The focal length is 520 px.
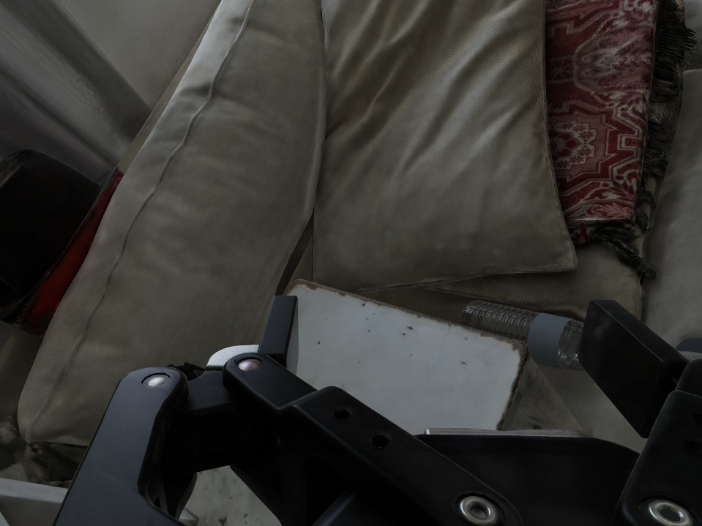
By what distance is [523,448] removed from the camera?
92 mm

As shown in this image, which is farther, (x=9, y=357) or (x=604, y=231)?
(x=9, y=357)

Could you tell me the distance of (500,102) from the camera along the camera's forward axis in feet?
2.236

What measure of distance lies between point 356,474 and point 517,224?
0.606 meters

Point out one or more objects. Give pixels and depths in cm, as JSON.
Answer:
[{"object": "red patterned cushion", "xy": [583, 41], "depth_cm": 73.7}]

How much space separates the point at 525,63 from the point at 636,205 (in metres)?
0.232

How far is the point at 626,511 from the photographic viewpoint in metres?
0.072

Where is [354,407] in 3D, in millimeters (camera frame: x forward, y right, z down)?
(91, 1, 25)

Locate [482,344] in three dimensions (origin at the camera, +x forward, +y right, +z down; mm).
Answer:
(439, 109, 68)

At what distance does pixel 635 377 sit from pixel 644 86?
69.0 cm

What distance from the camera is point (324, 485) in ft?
0.315

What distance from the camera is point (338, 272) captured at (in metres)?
0.753

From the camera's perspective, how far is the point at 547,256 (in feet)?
2.110

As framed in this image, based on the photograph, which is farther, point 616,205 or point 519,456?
point 616,205

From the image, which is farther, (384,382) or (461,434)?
(384,382)

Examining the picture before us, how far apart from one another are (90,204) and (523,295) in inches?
23.08

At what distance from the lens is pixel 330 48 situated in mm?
757

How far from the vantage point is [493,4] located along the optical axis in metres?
0.737
